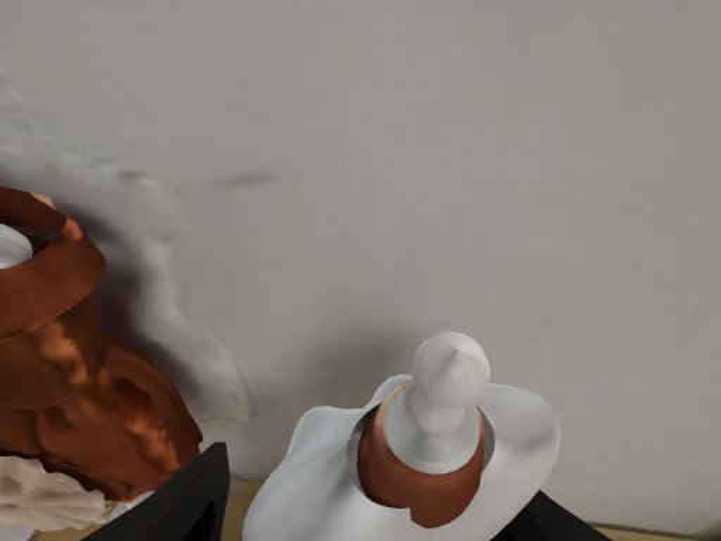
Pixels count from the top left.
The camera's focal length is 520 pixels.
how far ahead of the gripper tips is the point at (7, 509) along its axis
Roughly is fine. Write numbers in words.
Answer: Four centimetres
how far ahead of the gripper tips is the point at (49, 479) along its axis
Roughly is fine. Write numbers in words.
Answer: Three centimetres
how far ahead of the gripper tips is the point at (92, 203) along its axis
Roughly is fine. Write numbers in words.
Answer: Five centimetres
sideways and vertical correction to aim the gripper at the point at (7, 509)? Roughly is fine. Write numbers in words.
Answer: Left: thirteen centimetres and down: six centimetres
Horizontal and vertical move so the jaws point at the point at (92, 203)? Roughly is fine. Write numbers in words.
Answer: Left: eight centimetres and up: six centimetres
